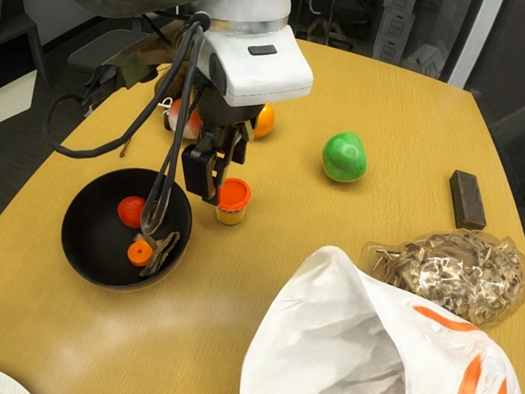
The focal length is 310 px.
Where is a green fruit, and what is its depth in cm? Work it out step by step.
Position in the image: (349, 156)
Endpoints: (338, 133), (350, 181)
Size in pixels = sqrt((350 - 338)^2 + (181 - 133)^2) = 49 px
Physical size ≈ 8.0 cm
Distance from the camera = focal length * physical size / size in pixels = 310 * 8.0 / 49 = 50.6 cm
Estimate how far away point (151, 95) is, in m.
0.622
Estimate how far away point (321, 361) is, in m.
0.271
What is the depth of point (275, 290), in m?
0.371
